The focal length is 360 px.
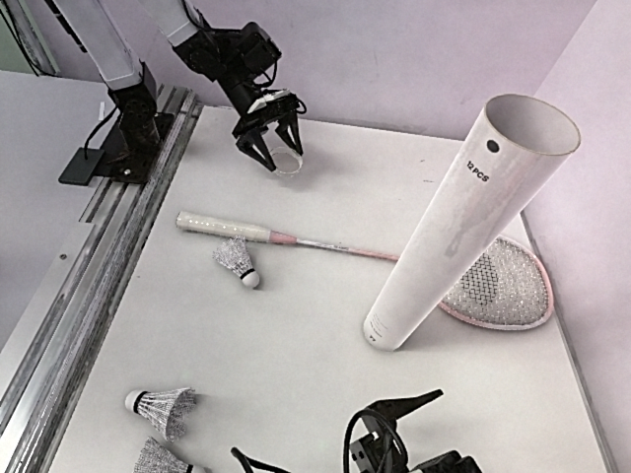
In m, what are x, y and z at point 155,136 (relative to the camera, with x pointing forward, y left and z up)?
(0.690, 0.310, 0.193)

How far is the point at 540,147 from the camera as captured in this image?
0.273m

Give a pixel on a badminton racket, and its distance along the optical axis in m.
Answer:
[225, 229], 0.609 m

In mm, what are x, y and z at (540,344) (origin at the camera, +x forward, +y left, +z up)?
(571, -360, -173)

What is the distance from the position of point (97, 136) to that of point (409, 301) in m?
0.694

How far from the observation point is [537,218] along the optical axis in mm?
705

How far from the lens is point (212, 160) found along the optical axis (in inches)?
28.88

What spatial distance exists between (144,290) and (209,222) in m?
0.148

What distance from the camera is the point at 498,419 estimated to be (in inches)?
19.66

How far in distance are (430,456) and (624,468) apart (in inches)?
10.54

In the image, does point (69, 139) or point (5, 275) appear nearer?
point (5, 275)

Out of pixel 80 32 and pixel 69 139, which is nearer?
pixel 80 32

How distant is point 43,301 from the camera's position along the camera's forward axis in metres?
0.515

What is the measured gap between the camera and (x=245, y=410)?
47.4 cm

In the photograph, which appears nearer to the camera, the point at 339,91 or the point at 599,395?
the point at 599,395

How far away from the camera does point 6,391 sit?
44.6 cm

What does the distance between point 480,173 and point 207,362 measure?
43.0cm

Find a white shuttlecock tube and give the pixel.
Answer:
[450, 233]

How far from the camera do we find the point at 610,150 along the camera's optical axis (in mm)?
552
